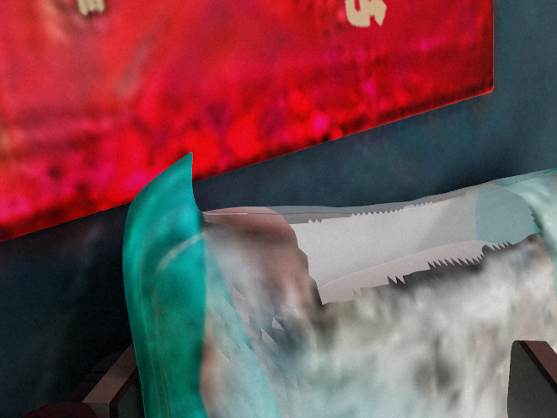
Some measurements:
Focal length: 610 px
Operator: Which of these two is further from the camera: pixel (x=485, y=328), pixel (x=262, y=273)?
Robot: pixel (x=485, y=328)
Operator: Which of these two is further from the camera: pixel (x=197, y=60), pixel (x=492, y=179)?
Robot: pixel (x=492, y=179)
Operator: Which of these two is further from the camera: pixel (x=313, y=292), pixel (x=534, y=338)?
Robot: pixel (x=534, y=338)
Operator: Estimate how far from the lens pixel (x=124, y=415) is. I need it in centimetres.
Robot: 11.5
